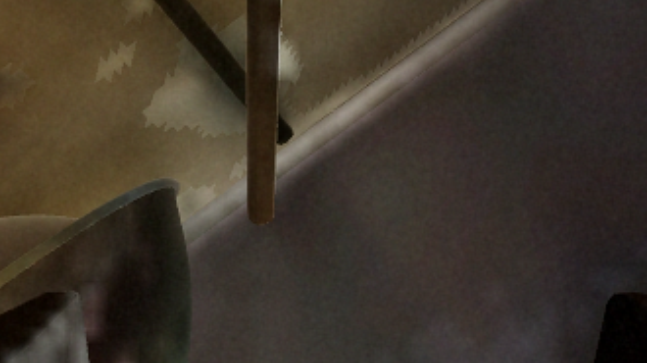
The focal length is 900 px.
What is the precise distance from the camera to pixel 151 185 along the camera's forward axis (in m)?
0.208

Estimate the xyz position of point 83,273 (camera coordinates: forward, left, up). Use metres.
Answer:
(0.181, 0.049, -0.019)

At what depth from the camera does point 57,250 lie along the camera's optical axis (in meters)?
0.175

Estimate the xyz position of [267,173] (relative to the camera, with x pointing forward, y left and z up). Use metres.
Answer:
(0.179, 0.011, 0.002)

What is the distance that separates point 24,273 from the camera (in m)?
0.169

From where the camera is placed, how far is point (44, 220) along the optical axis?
22.0 cm

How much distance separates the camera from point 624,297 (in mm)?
72

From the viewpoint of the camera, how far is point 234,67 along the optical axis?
0.839 feet

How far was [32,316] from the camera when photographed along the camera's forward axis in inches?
2.42

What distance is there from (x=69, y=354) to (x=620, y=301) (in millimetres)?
43

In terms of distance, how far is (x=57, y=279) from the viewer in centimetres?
17.5

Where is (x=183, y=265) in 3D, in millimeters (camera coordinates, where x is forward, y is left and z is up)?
(225, 36, -21)

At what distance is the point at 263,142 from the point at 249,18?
0.086 ft

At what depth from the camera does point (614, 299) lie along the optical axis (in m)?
0.074
